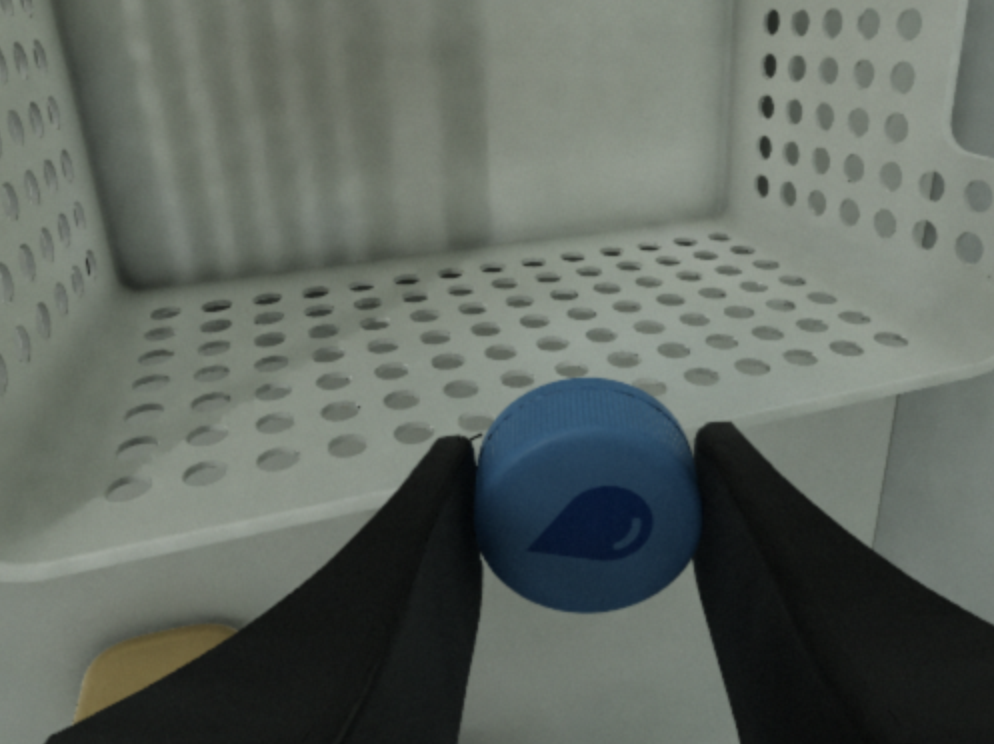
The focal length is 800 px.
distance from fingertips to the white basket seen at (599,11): 8.5 inches
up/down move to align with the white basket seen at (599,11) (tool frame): up 2.1 inches
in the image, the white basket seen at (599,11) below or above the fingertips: above
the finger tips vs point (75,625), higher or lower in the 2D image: higher
